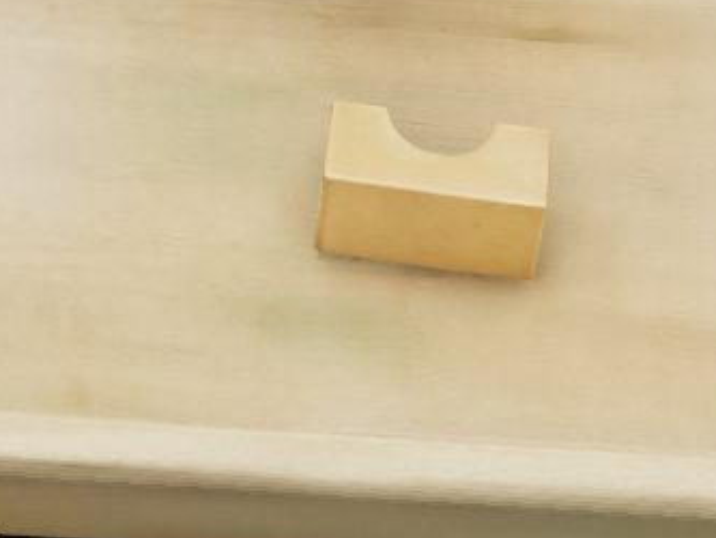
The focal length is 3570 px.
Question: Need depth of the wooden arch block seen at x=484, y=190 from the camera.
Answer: about 1.20 metres

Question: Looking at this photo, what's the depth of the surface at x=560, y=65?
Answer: about 1.30 metres

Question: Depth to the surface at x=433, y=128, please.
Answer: about 1.27 metres

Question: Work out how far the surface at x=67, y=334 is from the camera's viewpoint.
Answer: about 1.19 metres

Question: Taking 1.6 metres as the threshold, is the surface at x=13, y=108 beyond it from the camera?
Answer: no

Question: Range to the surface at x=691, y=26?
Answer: about 1.32 metres

